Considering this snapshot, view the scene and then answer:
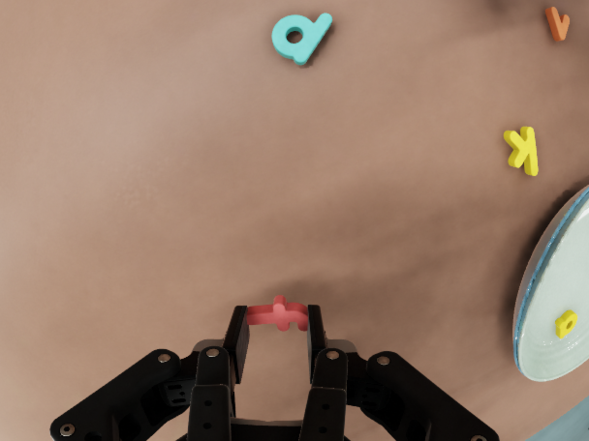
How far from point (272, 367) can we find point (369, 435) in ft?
0.464

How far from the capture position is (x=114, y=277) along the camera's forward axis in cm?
20.0

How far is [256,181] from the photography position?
0.589 feet

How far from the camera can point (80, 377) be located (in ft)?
0.779

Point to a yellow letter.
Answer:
(564,322)

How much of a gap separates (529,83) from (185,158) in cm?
24.0

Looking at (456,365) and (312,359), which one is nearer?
(312,359)

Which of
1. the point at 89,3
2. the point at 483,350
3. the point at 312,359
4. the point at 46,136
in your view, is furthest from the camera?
the point at 483,350

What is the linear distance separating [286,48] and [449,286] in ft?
0.627

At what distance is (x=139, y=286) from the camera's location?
7.94 inches

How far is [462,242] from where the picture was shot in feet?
0.629

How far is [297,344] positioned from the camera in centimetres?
21.5

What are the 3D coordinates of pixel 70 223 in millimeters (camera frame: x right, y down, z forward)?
(-167, 3, 187)

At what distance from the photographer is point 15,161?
172 mm

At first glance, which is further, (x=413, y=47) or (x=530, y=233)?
(x=530, y=233)

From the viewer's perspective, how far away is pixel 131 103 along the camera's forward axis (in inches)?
6.46

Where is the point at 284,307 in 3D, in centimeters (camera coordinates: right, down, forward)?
(-0.5, 4.2, 14.5)

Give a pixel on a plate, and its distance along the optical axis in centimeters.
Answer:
(524, 294), 16.8 centimeters

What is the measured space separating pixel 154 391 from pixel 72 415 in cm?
4.2
